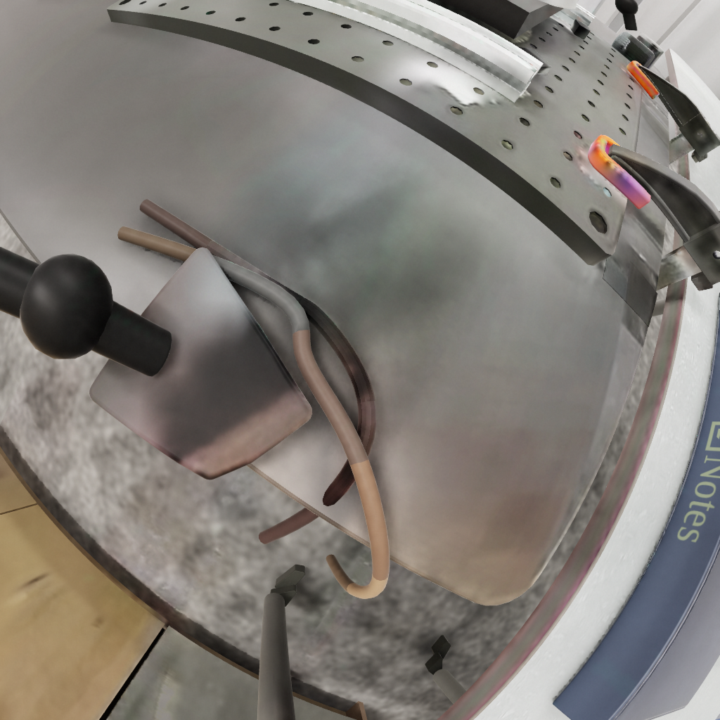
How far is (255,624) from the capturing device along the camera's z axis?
736mm

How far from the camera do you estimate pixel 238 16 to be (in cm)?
11.6

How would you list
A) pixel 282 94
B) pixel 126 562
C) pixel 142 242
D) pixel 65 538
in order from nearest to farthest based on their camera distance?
pixel 142 242 → pixel 282 94 → pixel 65 538 → pixel 126 562

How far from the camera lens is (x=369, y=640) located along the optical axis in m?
0.769

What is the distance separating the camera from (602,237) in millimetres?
118

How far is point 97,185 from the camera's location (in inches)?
4.11

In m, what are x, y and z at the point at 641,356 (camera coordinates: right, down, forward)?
(1.070, -0.015, 1.048)

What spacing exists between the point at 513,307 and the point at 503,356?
1.9 centimetres

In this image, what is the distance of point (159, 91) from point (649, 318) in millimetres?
261

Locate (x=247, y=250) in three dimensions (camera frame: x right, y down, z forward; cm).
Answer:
(-3.7, -3.6, 10.8)

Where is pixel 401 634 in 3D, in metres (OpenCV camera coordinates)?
(0.118, 0.774, 0.784)

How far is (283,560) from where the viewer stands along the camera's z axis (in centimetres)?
78.1

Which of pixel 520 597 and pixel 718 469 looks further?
pixel 520 597

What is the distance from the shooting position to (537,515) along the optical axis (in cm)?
10.7

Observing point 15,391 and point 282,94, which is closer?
point 282,94

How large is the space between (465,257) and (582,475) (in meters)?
0.094

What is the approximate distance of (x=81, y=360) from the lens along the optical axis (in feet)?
2.552

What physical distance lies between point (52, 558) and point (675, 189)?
108.5cm

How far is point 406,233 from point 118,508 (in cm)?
100.5

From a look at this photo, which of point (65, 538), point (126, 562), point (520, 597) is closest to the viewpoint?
point (65, 538)

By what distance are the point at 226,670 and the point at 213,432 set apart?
0.934m

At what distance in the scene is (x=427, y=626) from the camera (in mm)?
797

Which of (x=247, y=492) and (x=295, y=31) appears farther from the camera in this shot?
(x=247, y=492)
